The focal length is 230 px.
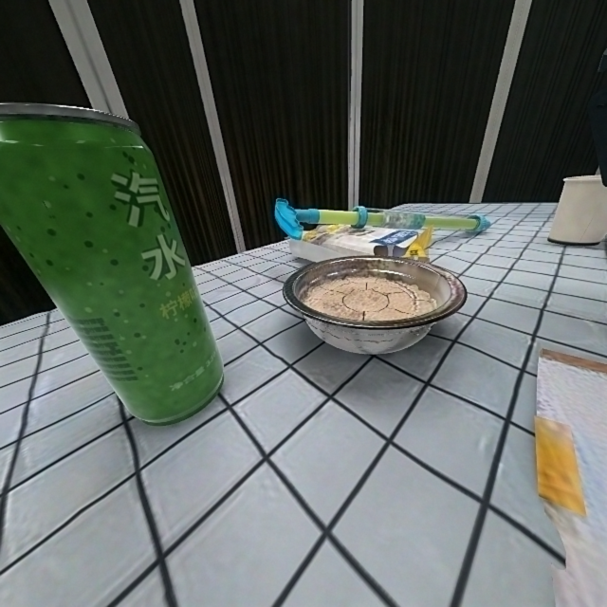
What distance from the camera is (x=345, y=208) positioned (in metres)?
0.927

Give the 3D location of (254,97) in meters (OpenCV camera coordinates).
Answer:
(-0.172, -0.727, 0.805)

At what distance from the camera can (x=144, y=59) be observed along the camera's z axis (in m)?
0.526

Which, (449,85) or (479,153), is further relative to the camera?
(479,153)

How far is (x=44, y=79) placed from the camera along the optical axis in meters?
0.377

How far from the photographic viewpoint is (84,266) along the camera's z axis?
82 millimetres

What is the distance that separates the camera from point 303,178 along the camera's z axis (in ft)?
2.958

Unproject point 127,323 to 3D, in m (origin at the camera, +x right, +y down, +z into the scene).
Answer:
(-0.073, 0.009, 0.095)

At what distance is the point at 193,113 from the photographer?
0.743 metres

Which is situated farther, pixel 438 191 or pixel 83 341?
pixel 438 191

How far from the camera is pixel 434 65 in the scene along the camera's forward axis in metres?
0.745

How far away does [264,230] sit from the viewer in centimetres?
103.1

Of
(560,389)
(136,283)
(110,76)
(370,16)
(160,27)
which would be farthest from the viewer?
(370,16)

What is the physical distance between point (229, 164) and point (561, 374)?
1094mm

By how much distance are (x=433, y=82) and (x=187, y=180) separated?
34.27 inches

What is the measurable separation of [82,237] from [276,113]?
98.7 cm

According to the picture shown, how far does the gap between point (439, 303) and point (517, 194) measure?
1.114 m
